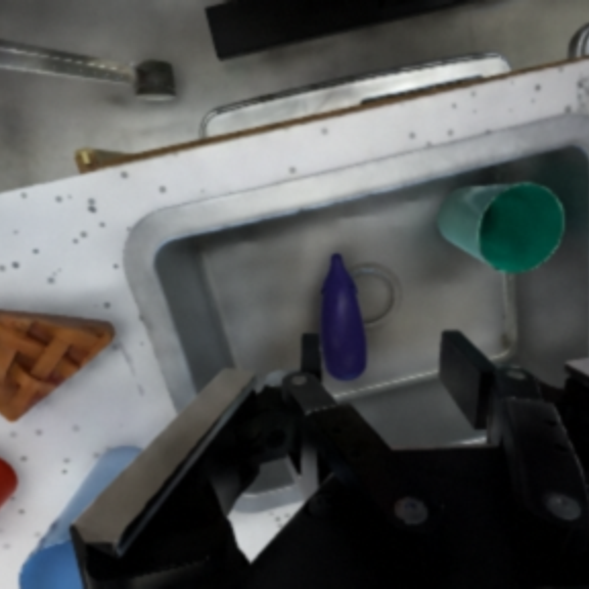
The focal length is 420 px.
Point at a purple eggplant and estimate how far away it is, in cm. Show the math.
Location: (340, 326)
Edges: (344, 265), (344, 379)
Span in the image = 379 - 265 = 114 px
Real span ≈ 7.6 cm
Depth = focal length · real span / span in the image = 420 · 7.6 / 114 = 28.0 cm
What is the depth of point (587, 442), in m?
0.115
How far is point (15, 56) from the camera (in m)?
0.523
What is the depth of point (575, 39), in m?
0.320
